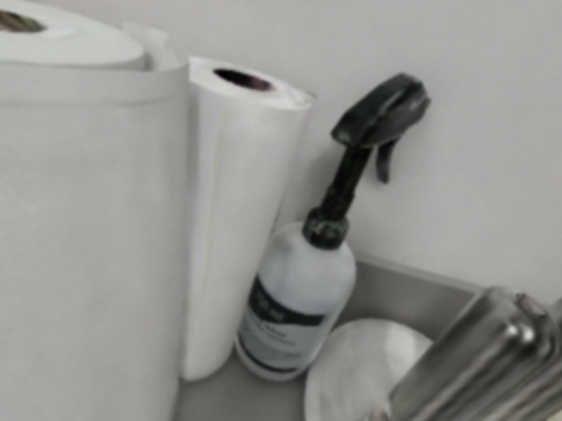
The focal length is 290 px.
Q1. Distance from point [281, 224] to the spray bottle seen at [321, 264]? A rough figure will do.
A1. 0.12 m

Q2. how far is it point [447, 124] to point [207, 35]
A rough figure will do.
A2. 0.23 m

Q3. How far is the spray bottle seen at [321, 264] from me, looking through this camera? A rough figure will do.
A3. 0.25 m

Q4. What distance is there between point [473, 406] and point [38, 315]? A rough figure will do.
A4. 0.24 m

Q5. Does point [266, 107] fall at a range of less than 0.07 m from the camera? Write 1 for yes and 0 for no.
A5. 0

